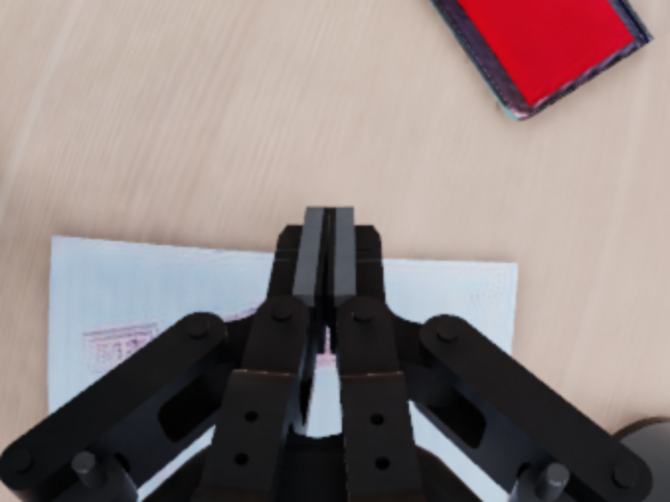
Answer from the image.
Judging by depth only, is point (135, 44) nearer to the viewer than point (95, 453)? no
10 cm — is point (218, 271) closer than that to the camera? no
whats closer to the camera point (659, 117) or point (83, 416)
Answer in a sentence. Point (83, 416) is nearer the lens.
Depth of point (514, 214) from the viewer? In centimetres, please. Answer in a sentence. Point (514, 214) sits about 24.0 cm away.
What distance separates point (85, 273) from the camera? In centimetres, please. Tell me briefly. Around 24.5 cm.
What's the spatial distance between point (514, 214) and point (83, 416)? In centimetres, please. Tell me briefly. Best guess: 19.5 cm.
